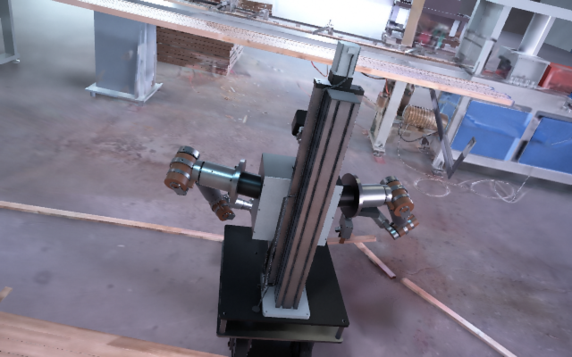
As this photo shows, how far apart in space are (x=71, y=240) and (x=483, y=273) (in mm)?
2411

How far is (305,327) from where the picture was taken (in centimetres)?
152.7

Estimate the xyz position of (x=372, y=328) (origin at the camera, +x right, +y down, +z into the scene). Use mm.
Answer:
(420, 733, 1972)

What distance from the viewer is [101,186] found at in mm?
2514

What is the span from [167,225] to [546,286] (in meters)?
2.377

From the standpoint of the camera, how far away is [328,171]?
3.837 ft

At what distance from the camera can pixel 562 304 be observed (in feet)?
8.013

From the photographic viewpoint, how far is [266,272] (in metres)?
1.398

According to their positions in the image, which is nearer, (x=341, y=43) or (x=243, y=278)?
(x=341, y=43)

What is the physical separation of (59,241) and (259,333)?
4.039 feet

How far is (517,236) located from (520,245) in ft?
0.439

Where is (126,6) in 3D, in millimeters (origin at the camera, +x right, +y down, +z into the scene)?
(-1100, -1186, 2795)

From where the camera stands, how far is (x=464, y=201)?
131.94 inches

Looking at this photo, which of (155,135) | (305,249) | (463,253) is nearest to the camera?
(305,249)

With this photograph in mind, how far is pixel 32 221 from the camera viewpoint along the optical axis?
2.134 m

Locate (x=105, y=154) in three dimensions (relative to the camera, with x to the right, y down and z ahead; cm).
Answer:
(-126.4, -16.6, 284.5)

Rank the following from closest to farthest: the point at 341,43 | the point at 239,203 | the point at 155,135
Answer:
1. the point at 341,43
2. the point at 239,203
3. the point at 155,135

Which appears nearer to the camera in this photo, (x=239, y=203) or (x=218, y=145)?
(x=239, y=203)

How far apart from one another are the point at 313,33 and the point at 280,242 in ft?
8.493

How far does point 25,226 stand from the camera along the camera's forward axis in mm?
2096

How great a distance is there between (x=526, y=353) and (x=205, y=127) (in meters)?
2.799

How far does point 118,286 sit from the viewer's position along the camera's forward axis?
1889 millimetres

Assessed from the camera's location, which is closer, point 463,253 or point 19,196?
point 19,196
